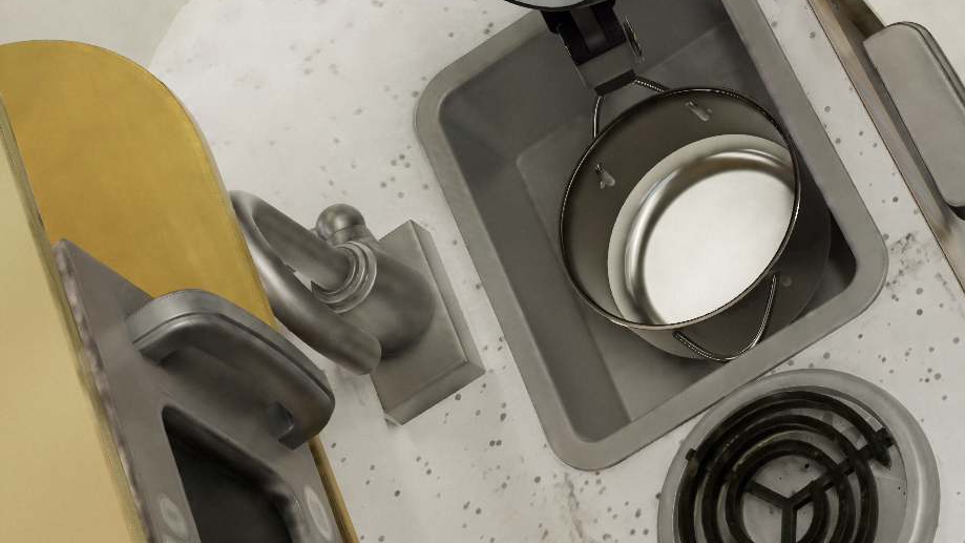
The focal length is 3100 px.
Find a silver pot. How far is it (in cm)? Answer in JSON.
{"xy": [708, 220], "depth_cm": 156.2}
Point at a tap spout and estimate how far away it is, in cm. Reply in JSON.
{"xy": [270, 224], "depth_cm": 141.9}
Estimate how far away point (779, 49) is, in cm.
150.1
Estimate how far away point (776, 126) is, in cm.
149.2
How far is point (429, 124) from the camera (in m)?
1.58
